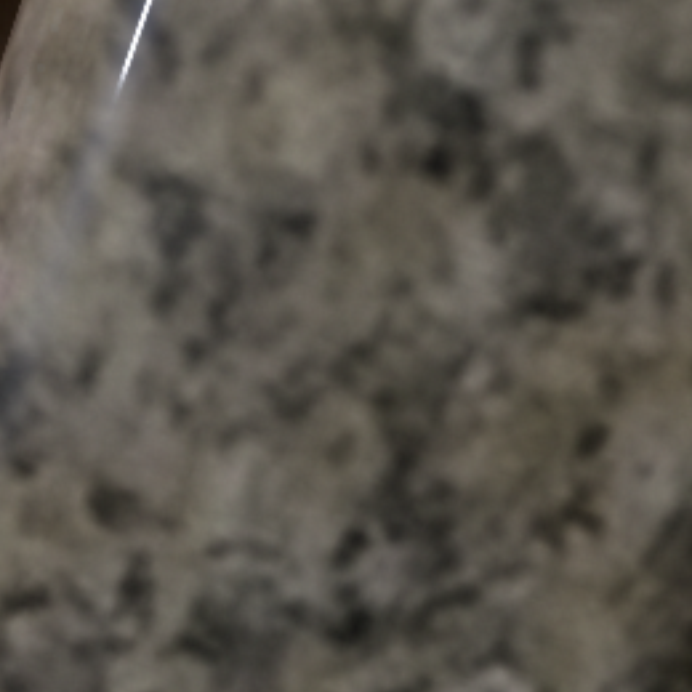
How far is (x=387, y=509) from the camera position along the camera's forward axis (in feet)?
0.653

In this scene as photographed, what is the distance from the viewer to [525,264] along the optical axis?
19.4 cm

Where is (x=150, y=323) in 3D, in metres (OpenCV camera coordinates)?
(-0.022, -0.002, 0.198)

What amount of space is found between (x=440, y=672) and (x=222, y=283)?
5.0cm

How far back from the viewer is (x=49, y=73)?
19.9cm

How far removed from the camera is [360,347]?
0.646 feet

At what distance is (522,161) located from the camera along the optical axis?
19.2cm

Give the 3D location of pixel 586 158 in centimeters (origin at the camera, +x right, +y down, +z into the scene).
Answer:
(2.6, -2.0, 19.2)

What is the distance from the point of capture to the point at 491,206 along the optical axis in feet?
0.635

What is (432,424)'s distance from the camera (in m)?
0.197

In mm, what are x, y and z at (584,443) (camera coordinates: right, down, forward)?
(26, 11, 196)

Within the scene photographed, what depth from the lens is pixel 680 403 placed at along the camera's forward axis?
0.640 feet

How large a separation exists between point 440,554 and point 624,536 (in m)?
0.020

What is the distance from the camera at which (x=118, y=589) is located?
0.203m
